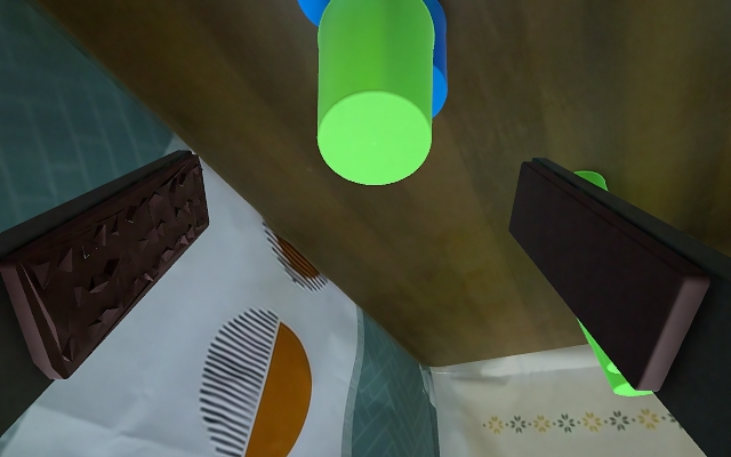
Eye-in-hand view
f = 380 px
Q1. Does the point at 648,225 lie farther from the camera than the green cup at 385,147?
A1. no

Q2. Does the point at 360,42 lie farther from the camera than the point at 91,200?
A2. yes

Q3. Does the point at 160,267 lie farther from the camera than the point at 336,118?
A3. no

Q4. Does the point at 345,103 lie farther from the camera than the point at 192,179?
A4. yes

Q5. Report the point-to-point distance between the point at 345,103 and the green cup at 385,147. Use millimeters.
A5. Best guess: 23 mm.

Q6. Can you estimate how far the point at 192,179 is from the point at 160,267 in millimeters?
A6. Roughly 24 mm.

